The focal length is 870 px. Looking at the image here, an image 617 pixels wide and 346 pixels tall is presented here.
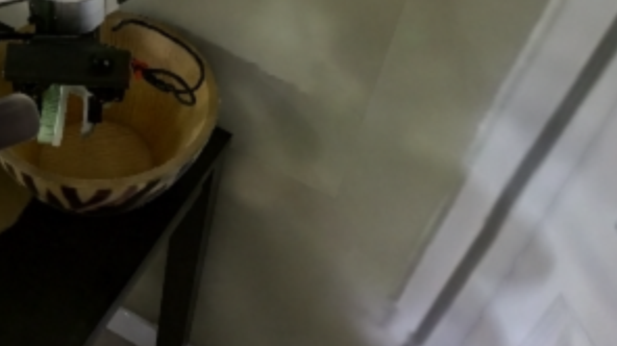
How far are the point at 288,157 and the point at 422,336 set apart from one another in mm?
373

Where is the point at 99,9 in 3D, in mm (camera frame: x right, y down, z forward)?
(-226, -177, 913)

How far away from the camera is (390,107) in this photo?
1.114 m

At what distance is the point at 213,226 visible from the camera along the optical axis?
4.756ft

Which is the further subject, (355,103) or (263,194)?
(263,194)

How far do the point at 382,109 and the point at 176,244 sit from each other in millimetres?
508

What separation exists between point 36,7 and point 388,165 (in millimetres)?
517

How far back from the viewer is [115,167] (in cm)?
117.5

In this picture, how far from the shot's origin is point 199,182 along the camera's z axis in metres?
1.206

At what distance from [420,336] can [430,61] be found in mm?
533

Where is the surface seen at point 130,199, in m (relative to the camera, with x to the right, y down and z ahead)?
(-0.212, 0.032, 1.023)

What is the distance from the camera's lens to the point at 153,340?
5.876 feet

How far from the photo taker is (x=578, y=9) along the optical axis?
92.2 cm

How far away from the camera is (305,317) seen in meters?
1.513

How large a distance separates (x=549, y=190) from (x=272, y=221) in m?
0.444

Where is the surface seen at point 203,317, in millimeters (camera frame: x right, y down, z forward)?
(-201, 276, 1664)

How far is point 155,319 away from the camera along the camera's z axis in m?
1.754

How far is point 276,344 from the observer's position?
1613 mm

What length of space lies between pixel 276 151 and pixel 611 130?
0.457 m
